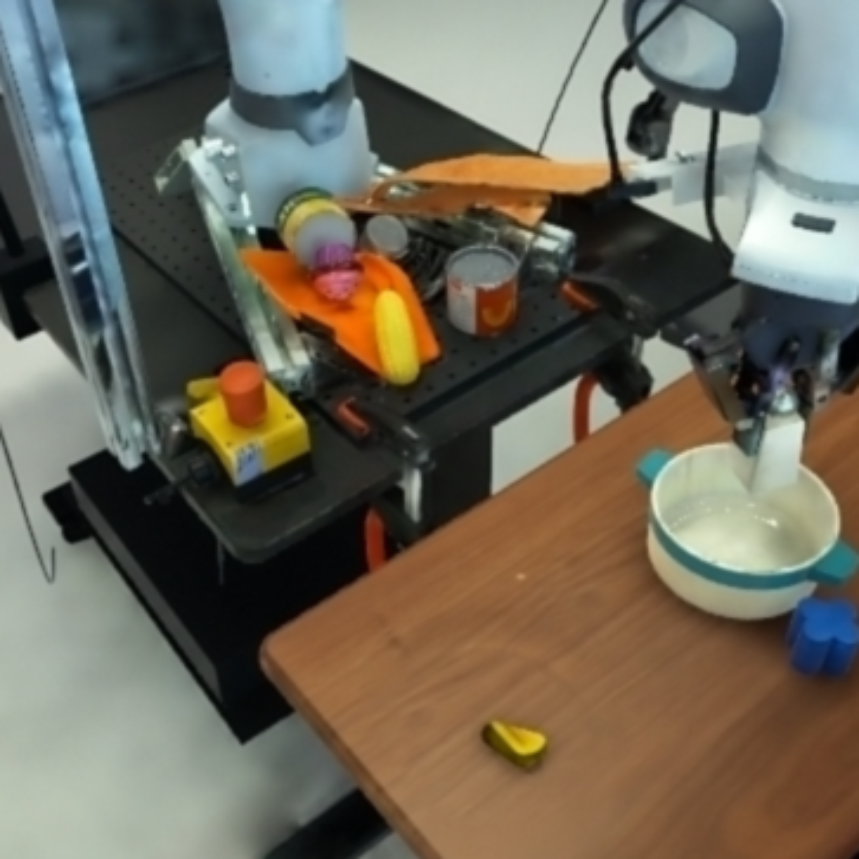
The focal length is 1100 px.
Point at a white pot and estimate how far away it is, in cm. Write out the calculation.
Pixel: (793, 543)
Edge pixels: (648, 543), (839, 514)
Size in the image = √((839 − 648)² + (543 − 514)²) = 193 px
True size ≈ 13.0 cm
Depth = focal length × true size ÷ size in the image = 1100 × 13.0 ÷ 193 = 74.1 cm
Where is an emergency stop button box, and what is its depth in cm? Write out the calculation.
Pixel: (268, 455)
Edge pixels: (220, 395), (267, 489)
Size in the image = √((267 − 220)² + (489 − 395)²) = 105 px
True size ≈ 9.0 cm
Depth = focal length × true size ÷ size in the image = 1100 × 9.0 ÷ 105 = 94.3 cm
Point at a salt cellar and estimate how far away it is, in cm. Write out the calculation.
Pixel: (777, 457)
Edge pixels: (743, 483), (804, 419)
Size in the image = √((804 − 743)² + (483 − 419)²) = 88 px
True size ≈ 6.2 cm
Depth = focal length × true size ÷ size in the image = 1100 × 6.2 ÷ 88 = 77.5 cm
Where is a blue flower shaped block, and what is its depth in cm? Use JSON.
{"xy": [834, 637], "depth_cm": 71.8}
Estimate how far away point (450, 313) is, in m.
1.045
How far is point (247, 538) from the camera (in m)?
0.889
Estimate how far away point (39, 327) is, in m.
1.217
